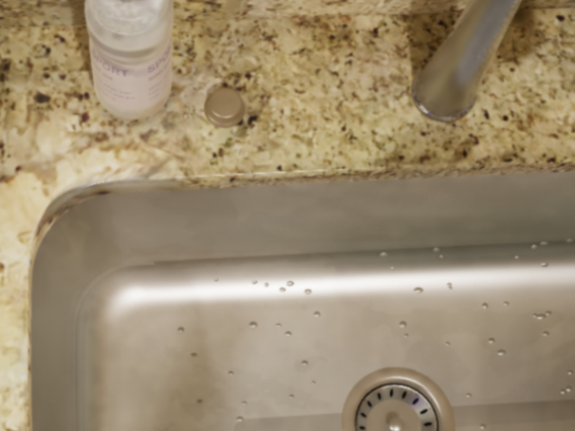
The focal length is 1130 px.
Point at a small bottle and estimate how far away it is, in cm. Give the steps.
Position in the image: (137, 65)
Edge pixels: (90, 54), (172, 53)
Size in pixels = √((172 - 90)² + (54 - 53)²) = 82 px
Real size ≈ 6.6 cm
Distance = focal length · real size / size in pixels = 1130 · 6.6 / 82 = 91.0 cm
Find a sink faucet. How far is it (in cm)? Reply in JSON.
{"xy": [439, 98], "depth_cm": 97.0}
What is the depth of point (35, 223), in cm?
95.8
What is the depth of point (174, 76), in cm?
100.3
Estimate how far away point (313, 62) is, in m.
1.013
